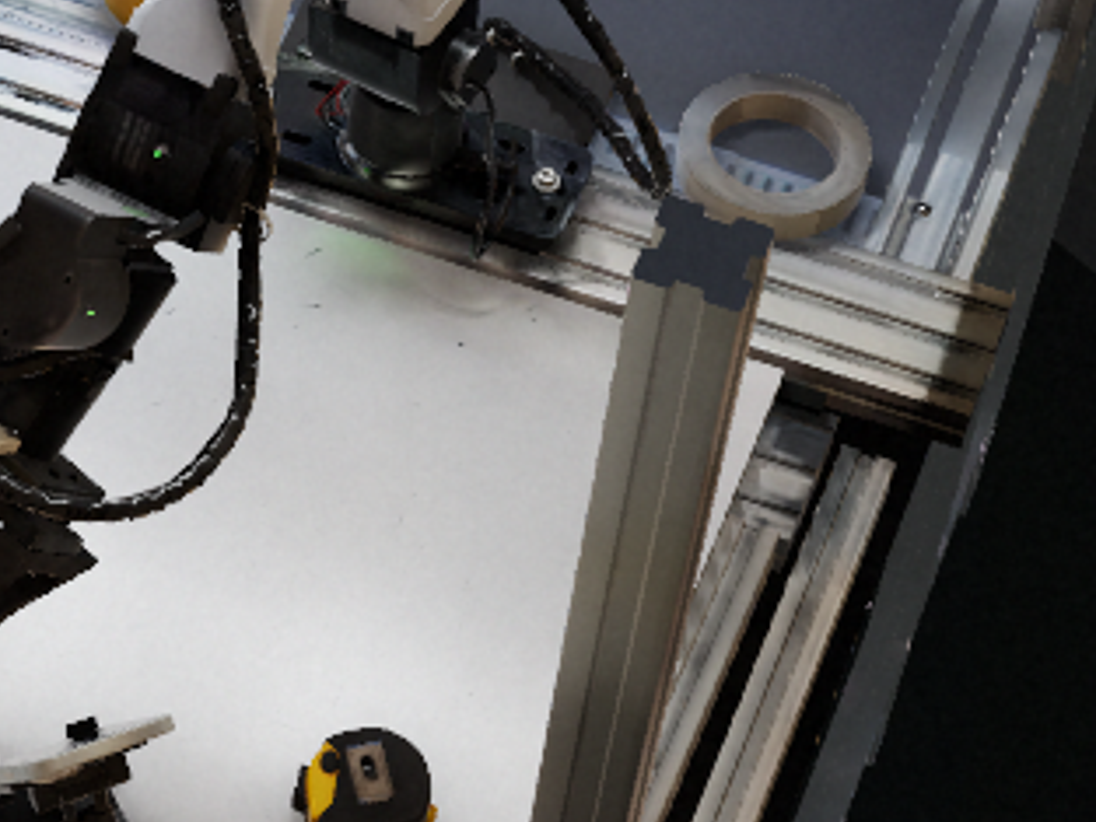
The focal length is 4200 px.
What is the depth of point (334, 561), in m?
2.15
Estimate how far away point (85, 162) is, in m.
1.94
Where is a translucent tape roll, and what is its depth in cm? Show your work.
Position in the image: (768, 99)
Edge pixels: (679, 122), (864, 183)
Size in the image = √((864 - 679)² + (183 - 122)²) = 195 px
True size ≈ 10.6 cm
Depth = focal length × true size / size in the image = 4200 × 10.6 / 195 = 228.3 cm
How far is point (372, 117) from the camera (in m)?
2.23
